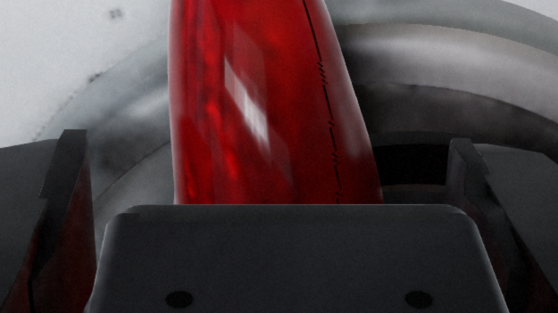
Which is further off, point (520,300) or point (400,124)? Tell me briefly.
Answer: Point (400,124) is more distant.
How far off is the red chili pepper seen at (251,34) from whoever took this picture, in inches? Tell me briefly.
Answer: 5.1 inches, roughly.
how far away is point (386,53) from the camera in this shot
[inches] Tell me briefly.
Answer: Close to 6.2 inches.
distance from camera to point (553,128), in inches? Tell me briefly.
Answer: Around 6.8 inches.
Distance of point (487,45) from the lens, in inches? Tell me briefly.
Answer: Roughly 6.2 inches.
What is the direct line distance between point (400,124) and the red chili pepper seen at (251,34), in inches? Tell me briefly.
Answer: About 1.9 inches.
is point (349,61) further away than 4.8 inches from cam
Answer: Yes.
Please tell me the depth of point (364,293) as seen from the camera. [inches] Tell me briefly.
Answer: The depth is 2.9 inches.
